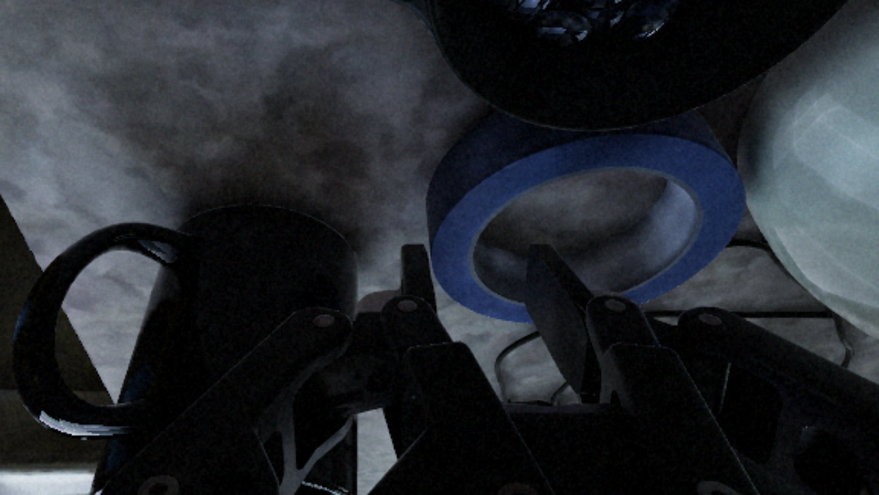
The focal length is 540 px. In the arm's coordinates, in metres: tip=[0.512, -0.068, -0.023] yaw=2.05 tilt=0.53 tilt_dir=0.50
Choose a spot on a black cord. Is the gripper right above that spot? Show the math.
Black cord: pixel (846, 344)
Spot straight below the gripper: (466, 228)
Gap right in the image: about 0.230 m
Gap up in the image: about -0.130 m
Image right, in the arm's axes = (cos(yaw), sin(yaw)) = (cos(2.05), sin(2.05)) = (-0.461, 0.887)
Image up, in the arm's axes = (-sin(yaw), cos(yaw)) = (-0.887, -0.461)
Move = gap right * image right + gap up * image up = 0.230 * (-0.461, 0.887) + (-0.130) * (-0.887, -0.461) = (0.009, 0.264) m
Goal = tip + move = (0.512, -0.068) + (0.009, 0.264) = (0.521, 0.196) m
Length of the move = sqrt(0.009^2 + 0.264^2) = 0.264 m
Lined up (within 0.02 m)? 0.264 >= 0.02, so no
